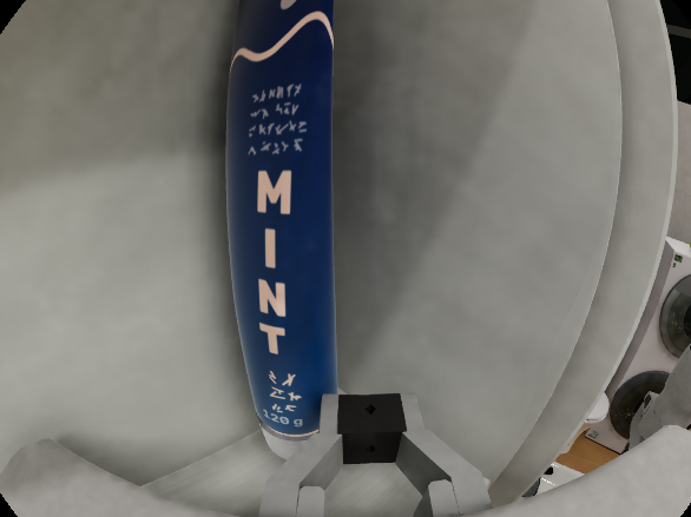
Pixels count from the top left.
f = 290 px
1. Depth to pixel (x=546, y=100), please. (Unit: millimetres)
About 48 mm
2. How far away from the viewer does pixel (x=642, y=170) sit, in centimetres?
About 3.8 cm
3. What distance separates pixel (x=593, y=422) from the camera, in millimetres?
About 941 mm
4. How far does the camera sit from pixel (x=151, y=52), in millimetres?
About 52 mm
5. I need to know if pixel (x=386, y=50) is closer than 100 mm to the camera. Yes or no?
Yes
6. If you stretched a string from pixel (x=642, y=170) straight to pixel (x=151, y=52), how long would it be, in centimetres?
About 12.7 cm
